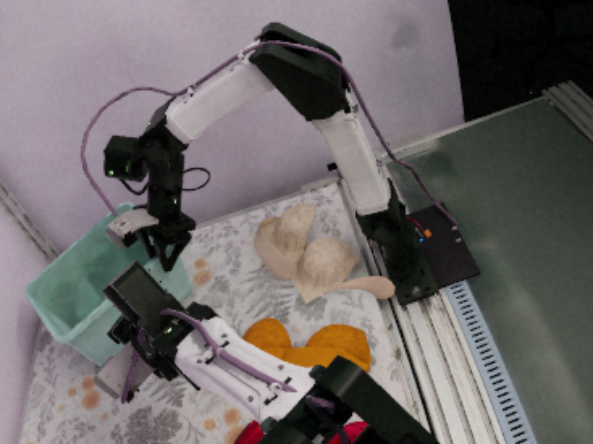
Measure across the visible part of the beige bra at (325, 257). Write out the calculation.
Physical size ≈ 12.1 cm
Edge pixels: (295, 288), (343, 240)
Size in the image = √((343 − 295)² + (288 − 240)²) = 68 px
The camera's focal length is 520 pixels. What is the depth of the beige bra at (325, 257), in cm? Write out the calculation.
Depth = focal length × physical size ÷ size in the image = 520 × 12.1 ÷ 68 = 92.5 cm
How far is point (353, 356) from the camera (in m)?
0.736
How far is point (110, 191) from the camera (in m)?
1.138
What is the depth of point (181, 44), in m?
0.937
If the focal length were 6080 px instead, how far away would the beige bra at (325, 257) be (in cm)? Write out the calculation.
Depth = focal length × physical size ÷ size in the image = 6080 × 12.1 ÷ 68 = 1081.9 cm
